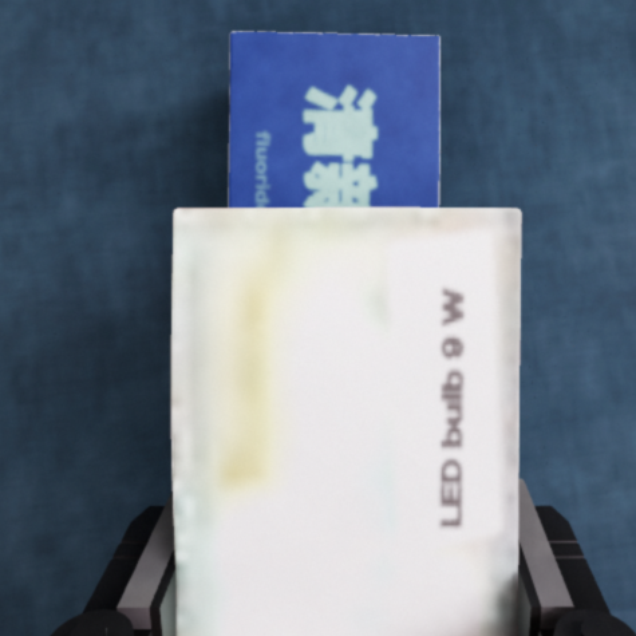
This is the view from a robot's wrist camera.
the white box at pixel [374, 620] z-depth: 12 centimeters
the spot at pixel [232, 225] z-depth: 11 centimeters
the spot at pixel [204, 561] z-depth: 12 centimeters
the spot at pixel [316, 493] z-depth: 12 centimeters
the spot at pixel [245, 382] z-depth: 11 centimeters
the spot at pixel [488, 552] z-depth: 12 centimeters
